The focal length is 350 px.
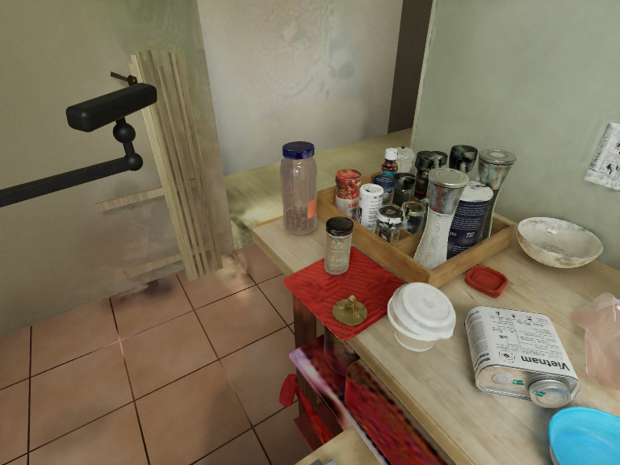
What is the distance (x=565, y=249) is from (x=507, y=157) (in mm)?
250

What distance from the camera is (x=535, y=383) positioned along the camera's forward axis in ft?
1.45

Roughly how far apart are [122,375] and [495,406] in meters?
1.53

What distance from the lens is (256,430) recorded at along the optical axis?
1.31 meters

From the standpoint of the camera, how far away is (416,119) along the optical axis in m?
0.97

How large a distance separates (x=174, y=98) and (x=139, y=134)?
23.3 cm

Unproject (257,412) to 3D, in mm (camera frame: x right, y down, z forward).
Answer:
(-207, 703, 1372)

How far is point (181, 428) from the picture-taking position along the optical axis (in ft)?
4.34

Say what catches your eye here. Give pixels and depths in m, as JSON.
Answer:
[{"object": "red mat", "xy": [324, 286], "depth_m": 0.647}, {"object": "salt grinder", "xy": [436, 248], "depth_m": 0.635}, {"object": "large jar", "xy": [300, 190], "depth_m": 0.723}, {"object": "coffee tin", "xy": [523, 346], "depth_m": 0.464}, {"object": "bowl", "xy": [567, 244], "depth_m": 0.729}, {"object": "small red lid", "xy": [495, 282], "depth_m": 0.649}]

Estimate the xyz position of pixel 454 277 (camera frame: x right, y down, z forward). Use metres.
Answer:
(0.276, 0.085, 0.667)

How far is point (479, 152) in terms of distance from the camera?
2.184 feet

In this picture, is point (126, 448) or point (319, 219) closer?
point (319, 219)

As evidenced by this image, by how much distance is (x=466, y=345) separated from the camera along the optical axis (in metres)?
0.54

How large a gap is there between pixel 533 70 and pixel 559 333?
1.664ft

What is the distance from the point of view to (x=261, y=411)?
137.5 centimetres

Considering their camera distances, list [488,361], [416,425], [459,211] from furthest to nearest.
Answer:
[416,425] → [459,211] → [488,361]

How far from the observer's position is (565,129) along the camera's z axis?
0.69m
